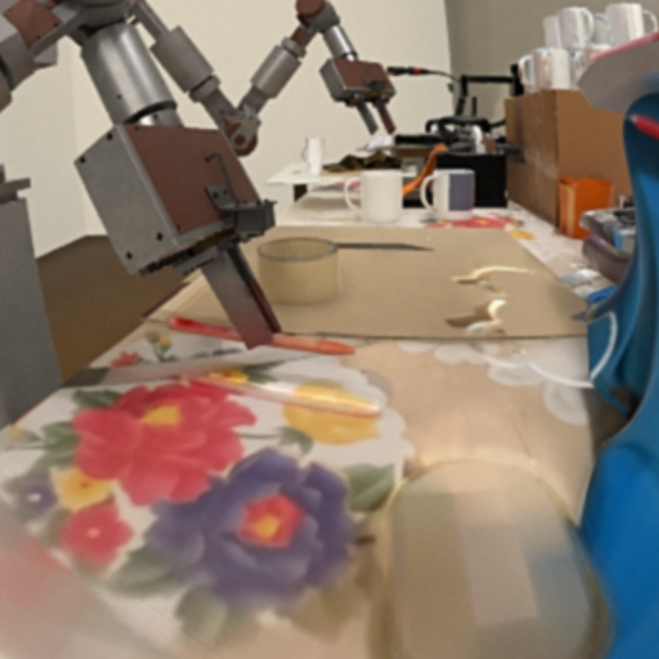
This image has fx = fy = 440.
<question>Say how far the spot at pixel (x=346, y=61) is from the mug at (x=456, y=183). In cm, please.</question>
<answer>33.3 cm</answer>
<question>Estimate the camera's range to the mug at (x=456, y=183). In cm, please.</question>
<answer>76.4 cm</answer>
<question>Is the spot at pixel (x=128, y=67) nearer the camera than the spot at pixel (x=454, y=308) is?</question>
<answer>Yes</answer>
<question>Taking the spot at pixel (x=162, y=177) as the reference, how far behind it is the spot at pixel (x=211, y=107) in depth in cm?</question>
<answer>54.9 cm</answer>
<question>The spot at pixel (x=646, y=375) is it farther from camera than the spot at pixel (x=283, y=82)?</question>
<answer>No</answer>
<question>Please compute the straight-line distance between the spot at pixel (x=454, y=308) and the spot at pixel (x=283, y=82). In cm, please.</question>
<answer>67.5 cm</answer>
